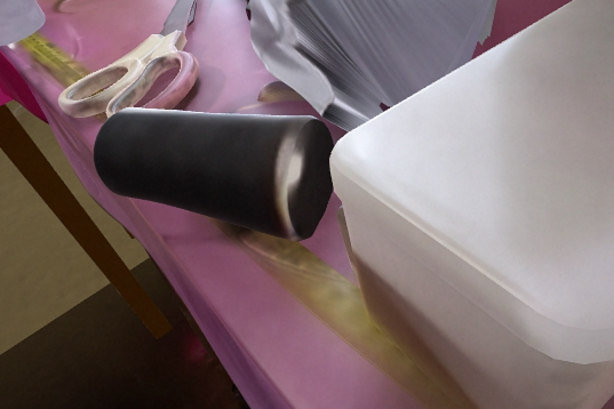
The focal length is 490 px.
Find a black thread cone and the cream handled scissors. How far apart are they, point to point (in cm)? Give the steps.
Black thread cone: pixel (292, 198), depth ≈ 17.7 cm
Cream handled scissors: pixel (133, 81), depth ≈ 30.3 cm
Difference in the image plane ≈ 13.5 cm
Depth difference = 30.3 − 17.7 = 12.6 cm
Distance = √(difference in the image plane² + depth difference²) = √(13.5² + 12.6²) = 18.5 cm
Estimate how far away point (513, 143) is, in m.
0.12
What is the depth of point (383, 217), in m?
0.11
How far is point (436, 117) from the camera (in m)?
0.13
